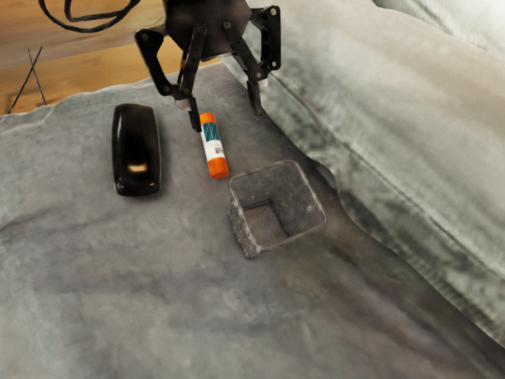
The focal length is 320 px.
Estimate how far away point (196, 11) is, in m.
0.293
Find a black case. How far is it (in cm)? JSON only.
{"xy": [132, 129], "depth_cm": 47.1}
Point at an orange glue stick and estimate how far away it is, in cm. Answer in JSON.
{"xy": [211, 139], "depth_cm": 48.9}
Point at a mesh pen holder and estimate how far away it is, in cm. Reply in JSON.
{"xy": [264, 229], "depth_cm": 46.9}
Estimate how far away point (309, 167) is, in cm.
52.1
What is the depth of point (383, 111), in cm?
36.5
